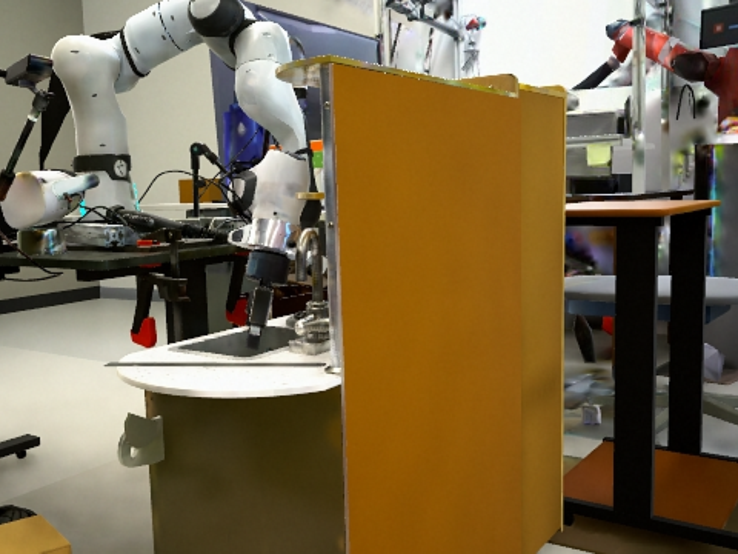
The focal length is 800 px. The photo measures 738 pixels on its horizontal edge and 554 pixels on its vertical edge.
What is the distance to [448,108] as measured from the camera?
50.98 inches

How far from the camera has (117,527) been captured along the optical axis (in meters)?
1.94

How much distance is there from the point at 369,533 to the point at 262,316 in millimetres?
385

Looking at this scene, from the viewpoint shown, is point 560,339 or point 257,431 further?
point 560,339

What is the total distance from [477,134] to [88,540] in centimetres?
131.2

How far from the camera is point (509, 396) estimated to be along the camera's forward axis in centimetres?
156.5

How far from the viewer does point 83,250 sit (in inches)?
61.84

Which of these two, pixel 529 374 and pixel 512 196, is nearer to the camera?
pixel 512 196

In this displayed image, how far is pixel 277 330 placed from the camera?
1447 mm

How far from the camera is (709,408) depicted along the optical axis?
2524mm

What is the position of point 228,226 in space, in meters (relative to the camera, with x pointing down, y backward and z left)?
(-0.110, -1.734, 0.308)

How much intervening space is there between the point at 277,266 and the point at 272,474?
35.9cm

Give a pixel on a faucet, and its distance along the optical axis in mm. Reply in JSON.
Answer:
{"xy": [317, 283], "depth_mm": 1241}

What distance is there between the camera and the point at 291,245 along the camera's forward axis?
1.35m

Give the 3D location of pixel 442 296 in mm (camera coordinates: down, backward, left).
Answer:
(31, -1304, -118)

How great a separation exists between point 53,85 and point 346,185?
1015 millimetres

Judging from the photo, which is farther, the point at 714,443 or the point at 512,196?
the point at 714,443

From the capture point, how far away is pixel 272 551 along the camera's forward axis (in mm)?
1177
